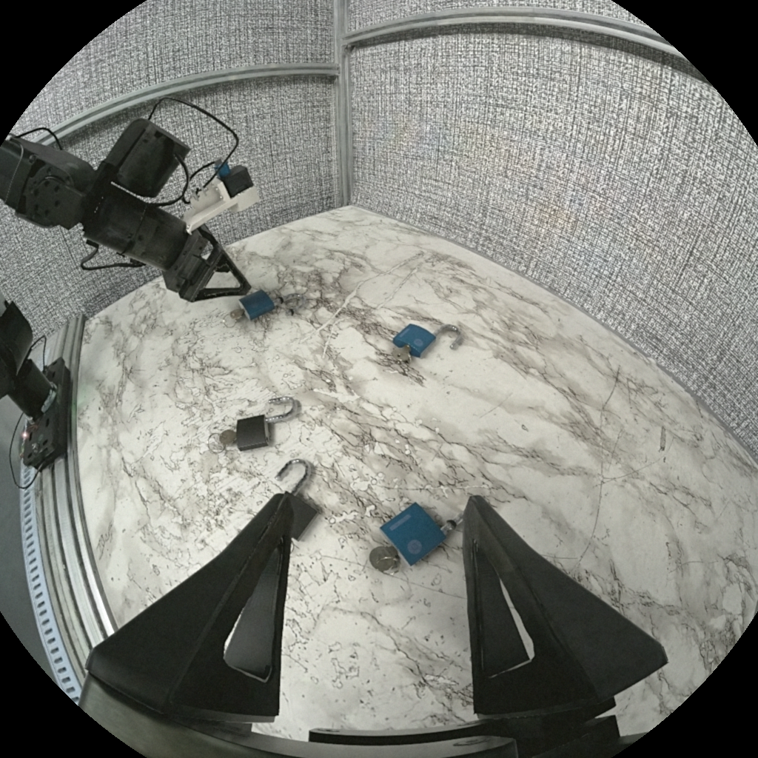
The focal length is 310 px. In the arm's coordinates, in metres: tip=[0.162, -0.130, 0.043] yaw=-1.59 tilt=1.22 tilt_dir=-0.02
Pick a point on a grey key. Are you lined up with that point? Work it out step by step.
Grey key: pixel (387, 562)
Where the gripper would land if it went straight down: (377, 561)
Offset right in the picture ≈ 0.007 m
Offset up in the picture ≈ -0.002 m
Picture right, in the arm's axes = (cos(yaw), sin(yaw)) = (cos(-1.59), sin(-1.59)) = (-0.019, -1.000)
Picture up, in the arm's axes = (-sin(yaw), cos(yaw)) = (1.000, -0.019)
Move = offset right × picture right + offset up × picture up = 0.007 × (-0.019, -1.000) + (-0.002) × (1.000, -0.019) = (-0.002, -0.007) m
Goal = tip + move = (0.162, -0.130) + (-0.002, -0.007) = (0.160, -0.137) m
Length of the move = √((-0.002)² + (-0.007)²) = 0.007 m
Lined up (within 0.02 m)? 0.007 < 0.02, so yes
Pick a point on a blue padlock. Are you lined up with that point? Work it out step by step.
Blue padlock: pixel (417, 344)
Where the gripper would land if it went straight down: (377, 561)
Offset right in the picture ≈ 0.044 m
Offset up in the picture ≈ 0.217 m
Picture right, in the arm's axes = (cos(yaw), sin(yaw)) = (cos(-1.59), sin(-1.59)) = (-0.019, -1.000)
Picture up, in the arm's axes = (-sin(yaw), cos(yaw)) = (1.000, -0.019)
Move = offset right × picture right + offset up × picture up = 0.044 × (-0.019, -1.000) + 0.217 × (1.000, -0.019) = (0.216, -0.048) m
Goal = tip + move = (0.162, -0.130) + (0.216, -0.048) = (0.378, -0.178) m
Length of the move = √(0.216² + (-0.048)²) = 0.221 m
Lined up (within 0.02 m)? 0.221 ≥ 0.02, so no
